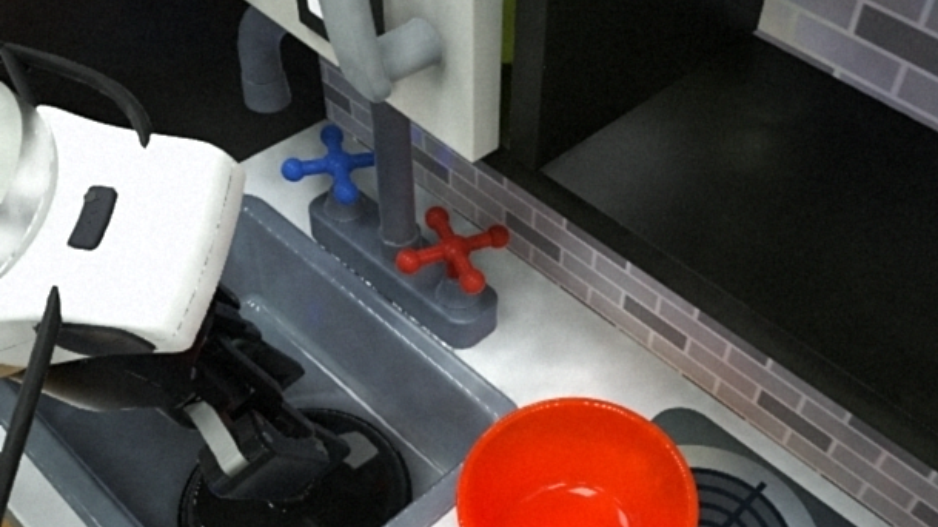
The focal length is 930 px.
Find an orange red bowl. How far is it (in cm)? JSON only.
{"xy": [569, 501], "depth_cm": 45.1}
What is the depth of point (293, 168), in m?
0.505
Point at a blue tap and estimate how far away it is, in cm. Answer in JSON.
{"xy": [335, 167], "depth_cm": 51.0}
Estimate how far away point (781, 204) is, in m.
0.293
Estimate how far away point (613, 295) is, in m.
0.517
